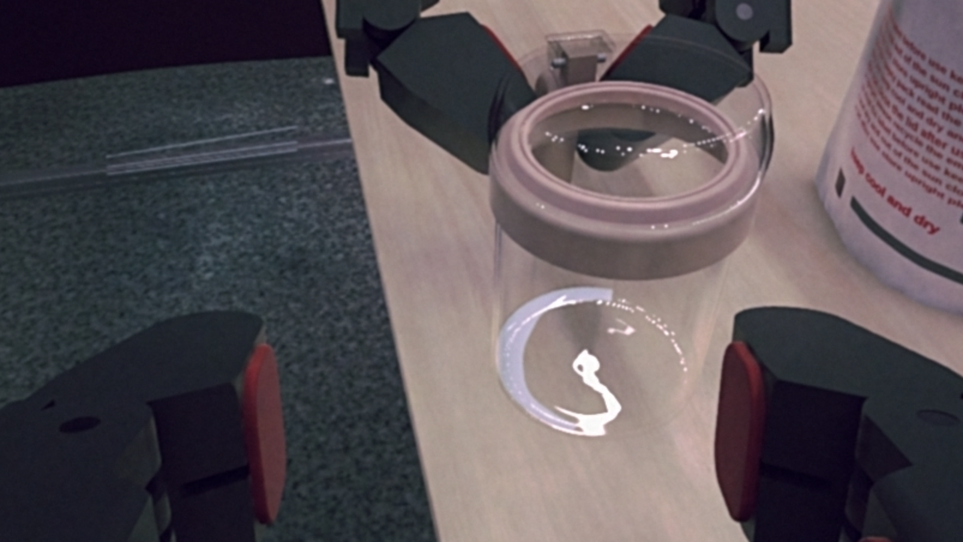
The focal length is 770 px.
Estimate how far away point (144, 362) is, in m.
0.149
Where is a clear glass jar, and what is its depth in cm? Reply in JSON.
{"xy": [594, 300], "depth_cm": 21.4}
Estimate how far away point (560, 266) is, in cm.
20.8
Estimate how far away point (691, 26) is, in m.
0.266
